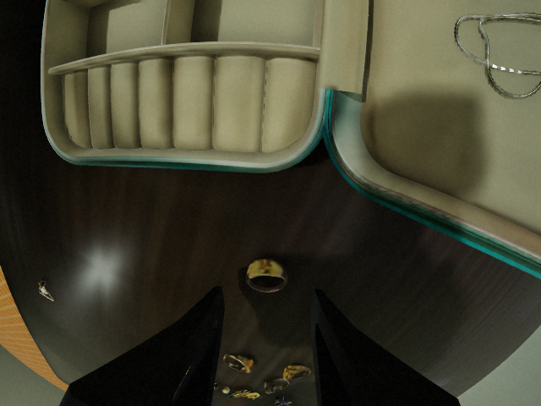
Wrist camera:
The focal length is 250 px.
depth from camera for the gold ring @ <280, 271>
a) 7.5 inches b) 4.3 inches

b)

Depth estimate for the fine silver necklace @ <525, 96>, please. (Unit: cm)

3.2 centimeters.

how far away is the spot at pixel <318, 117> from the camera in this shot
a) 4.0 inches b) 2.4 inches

b)

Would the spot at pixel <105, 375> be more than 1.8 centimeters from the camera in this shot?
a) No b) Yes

b)

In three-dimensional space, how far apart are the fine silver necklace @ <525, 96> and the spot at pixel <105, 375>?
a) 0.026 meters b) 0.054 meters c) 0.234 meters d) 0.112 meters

d)

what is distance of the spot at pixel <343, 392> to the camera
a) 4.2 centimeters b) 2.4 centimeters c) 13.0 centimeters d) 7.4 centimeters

d)

